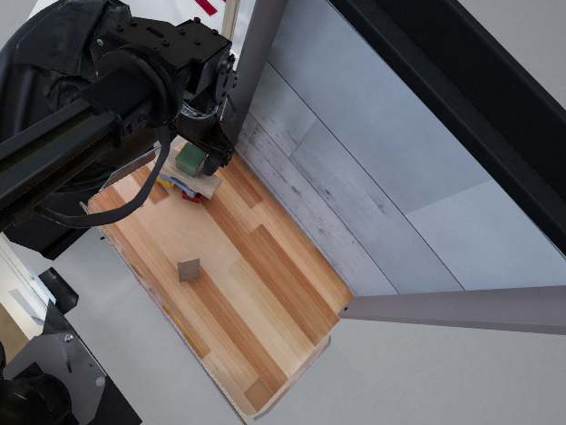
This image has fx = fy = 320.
1. I want to know how far point <135, 110> is from the camera. Answer in inches. No need to be exact. Return JSON.
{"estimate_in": 6}
2. How far away does point <234, 264> sit from the point where this was shot? Answer in inches. No need to be exact. Return JSON.
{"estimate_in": 20}
3. How far from the camera would you say point <26, 69> is? Answer in inches. No need to be exact. Return JSON.
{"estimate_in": 19}
4. Quick sanity check: point <301, 363> more than 50 inches out from the camera? Return JSON.
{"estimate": false}
5. Work out how far point <488, 141> is from the camera's viewpoint. Answer in inches. No need to be exact. Return JSON.
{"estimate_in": 9}
6. Estimate the extra distance from the camera to point <13, 389> compared with point <82, 153>. Answer in inches. No need to be exact. Return JSON.
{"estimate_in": 6}
7. how far is it point <135, 110> to point <488, 141>
Answer in inches. No need to be exact. Return JSON.
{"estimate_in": 9}
